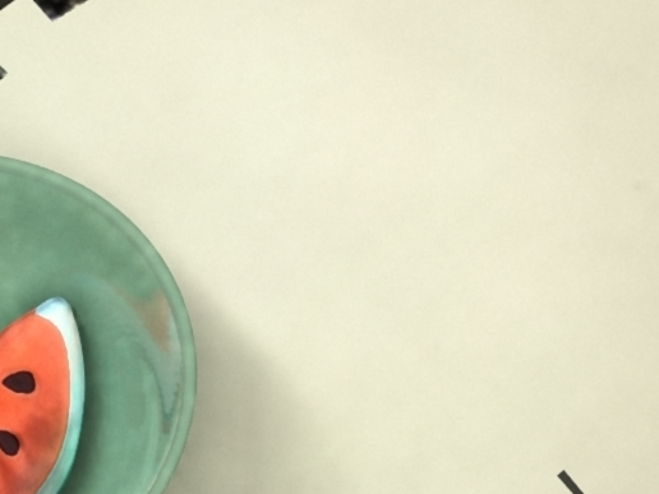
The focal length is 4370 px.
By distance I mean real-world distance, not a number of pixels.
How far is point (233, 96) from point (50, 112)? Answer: Just about 0.06 meters.
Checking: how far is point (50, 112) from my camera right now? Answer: Roughly 1.50 meters from the viewpoint.
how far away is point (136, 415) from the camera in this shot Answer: The camera is 1.40 meters from point (136, 415).
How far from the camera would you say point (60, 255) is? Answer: 1.40 meters or so.
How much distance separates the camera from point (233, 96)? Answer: Roughly 1.50 meters from the viewpoint.
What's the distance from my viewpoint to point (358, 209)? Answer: It's roughly 1.48 meters from the lens.
